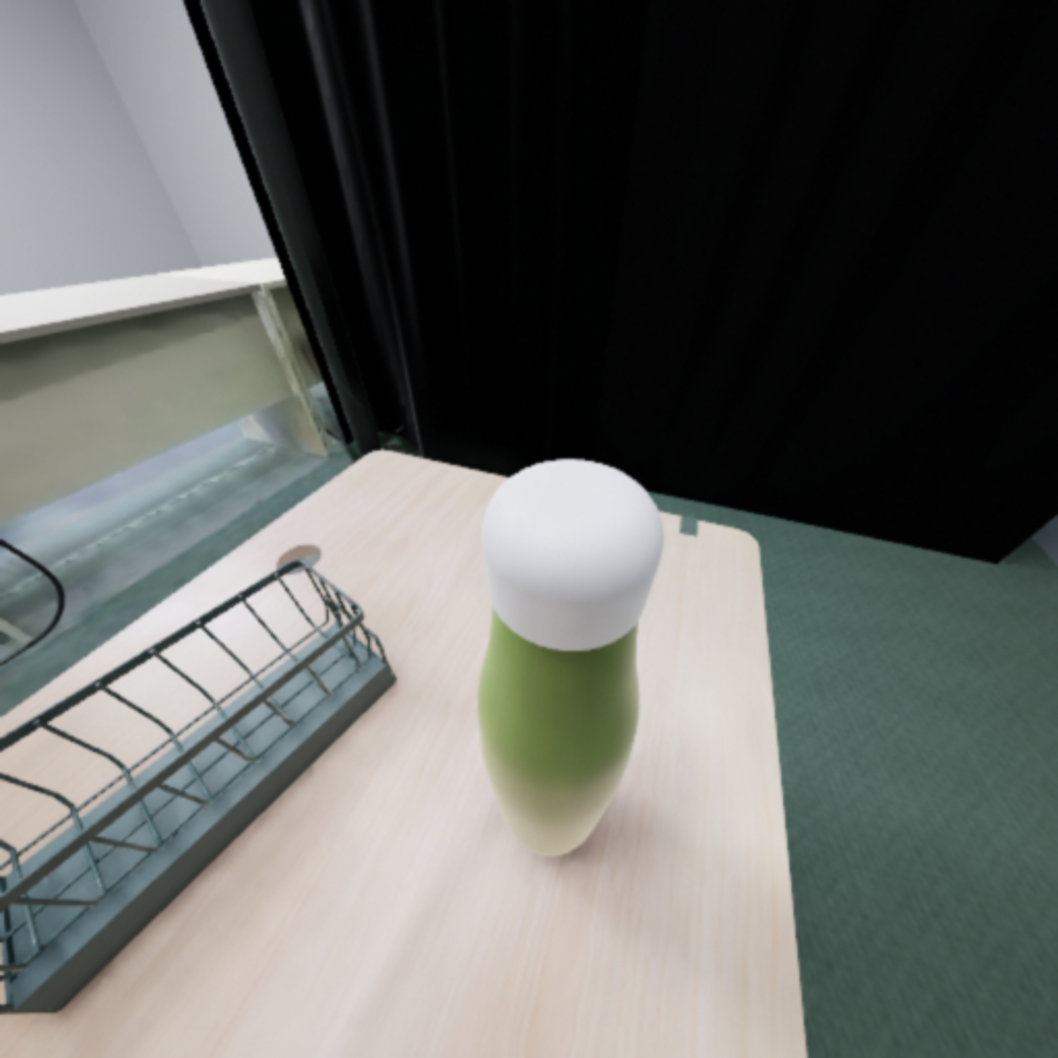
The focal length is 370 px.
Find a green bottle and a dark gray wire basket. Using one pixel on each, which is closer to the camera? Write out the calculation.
Green bottle: pixel (546, 796), depth ≈ 13.3 cm
Dark gray wire basket: pixel (77, 935), depth ≈ 20.0 cm
Comparison: 13.3 < 20.0
Closer to the camera: green bottle
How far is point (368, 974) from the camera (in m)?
0.207
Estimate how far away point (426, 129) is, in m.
1.047
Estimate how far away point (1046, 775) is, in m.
0.860
